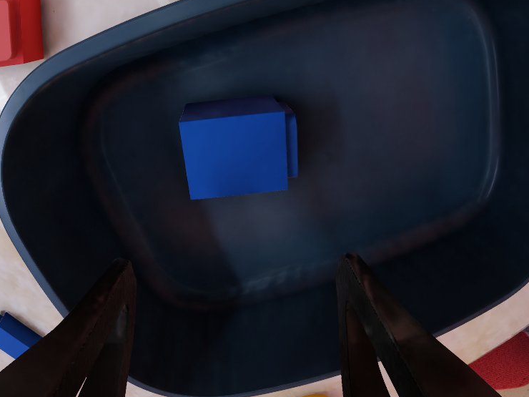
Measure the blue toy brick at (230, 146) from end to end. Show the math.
Physical span ~ 4.3 cm
Edges: (183, 152), (297, 140)
Span in the image = sqrt((297 - 183)**2 + (152 - 140)**2) = 115 px
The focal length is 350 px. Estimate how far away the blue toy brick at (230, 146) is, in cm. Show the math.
Distance from the camera = focal length * physical span / span in the image = 350 * 4.3 / 115 = 13.1 cm
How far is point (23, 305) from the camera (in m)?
0.205
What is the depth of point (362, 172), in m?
0.167
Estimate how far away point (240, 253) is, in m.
0.183
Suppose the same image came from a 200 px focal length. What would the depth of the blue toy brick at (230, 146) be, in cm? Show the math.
Distance from the camera = focal length * physical span / span in the image = 200 * 4.3 / 115 = 7.5 cm
